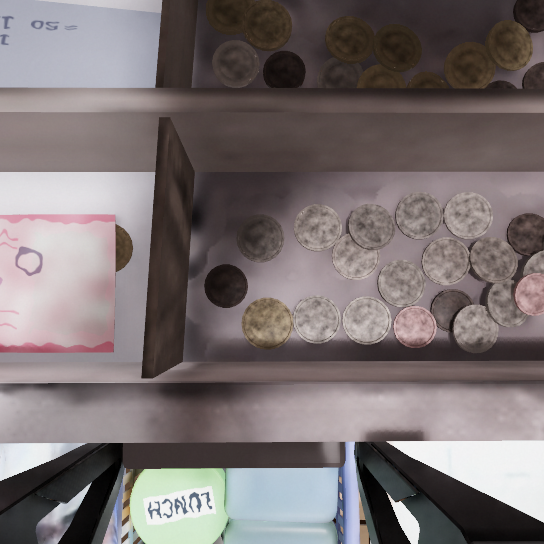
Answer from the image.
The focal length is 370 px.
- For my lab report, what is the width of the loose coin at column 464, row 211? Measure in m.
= 0.02
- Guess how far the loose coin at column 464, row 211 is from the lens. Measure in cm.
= 18
